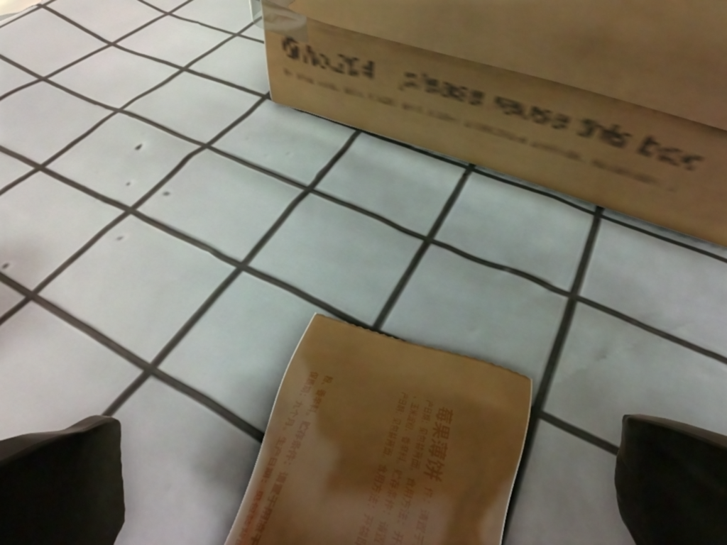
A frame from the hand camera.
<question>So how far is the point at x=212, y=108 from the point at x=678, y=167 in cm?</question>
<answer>Roughly 17.2 cm.</answer>
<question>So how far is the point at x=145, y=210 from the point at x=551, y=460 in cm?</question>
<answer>Roughly 14.6 cm.</answer>
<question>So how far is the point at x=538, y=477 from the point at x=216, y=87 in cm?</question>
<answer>Roughly 19.4 cm.</answer>
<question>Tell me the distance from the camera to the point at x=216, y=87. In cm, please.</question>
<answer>Roughly 19.5 cm.</answer>
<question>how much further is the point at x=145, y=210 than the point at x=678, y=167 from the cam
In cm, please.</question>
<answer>Roughly 2.3 cm.</answer>
